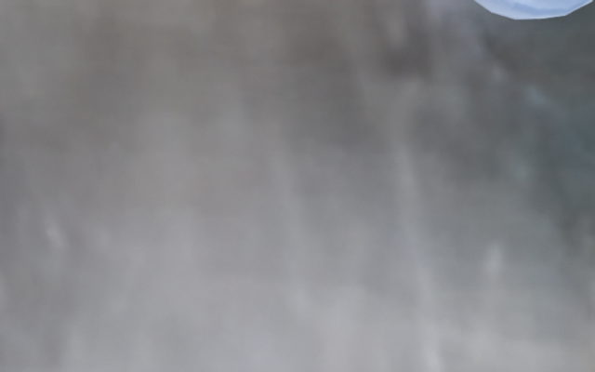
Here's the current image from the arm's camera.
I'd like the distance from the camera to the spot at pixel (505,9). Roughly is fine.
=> 9 cm
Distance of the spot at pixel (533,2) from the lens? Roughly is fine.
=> 9 cm
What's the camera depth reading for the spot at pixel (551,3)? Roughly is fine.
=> 9 cm
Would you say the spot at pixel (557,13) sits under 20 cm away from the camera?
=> yes
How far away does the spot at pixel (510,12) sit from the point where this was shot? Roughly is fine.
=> 9 cm
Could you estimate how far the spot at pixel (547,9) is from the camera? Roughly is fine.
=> 9 cm
